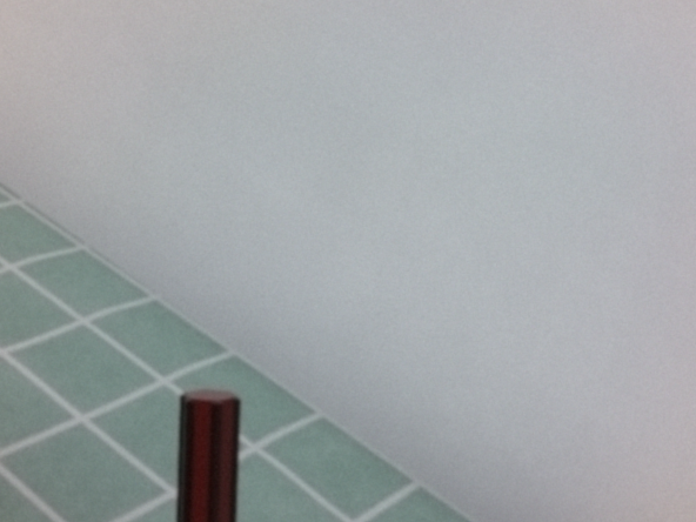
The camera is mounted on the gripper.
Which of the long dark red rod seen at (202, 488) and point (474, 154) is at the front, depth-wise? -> The long dark red rod seen at (202, 488)
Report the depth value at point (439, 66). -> 0.385 m
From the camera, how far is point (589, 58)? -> 0.352 m
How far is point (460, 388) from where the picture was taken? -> 0.410 m
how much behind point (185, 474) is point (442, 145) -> 0.244 m
